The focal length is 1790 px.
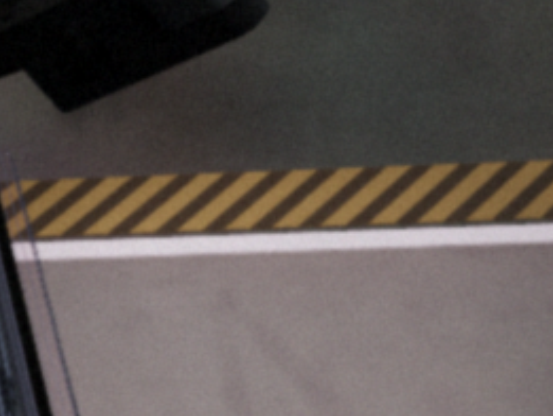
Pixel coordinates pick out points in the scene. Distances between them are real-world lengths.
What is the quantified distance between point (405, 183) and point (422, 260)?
0.324 feet

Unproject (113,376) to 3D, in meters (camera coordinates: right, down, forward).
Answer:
(-0.157, 0.162, 1.716)

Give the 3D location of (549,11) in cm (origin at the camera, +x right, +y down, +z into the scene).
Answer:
(30.2, -21.7, 200.1)

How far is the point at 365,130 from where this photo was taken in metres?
1.902

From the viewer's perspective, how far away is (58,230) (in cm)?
182.9

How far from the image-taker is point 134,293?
1776mm

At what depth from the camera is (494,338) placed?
1.730 m

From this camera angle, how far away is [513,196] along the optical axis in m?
1.837

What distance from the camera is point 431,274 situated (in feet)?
5.837

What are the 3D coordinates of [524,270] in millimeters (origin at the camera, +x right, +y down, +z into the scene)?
(243, 61, 1779)

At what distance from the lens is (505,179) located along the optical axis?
185.1 centimetres

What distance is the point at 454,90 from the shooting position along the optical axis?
1933mm

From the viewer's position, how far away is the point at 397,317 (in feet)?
5.738
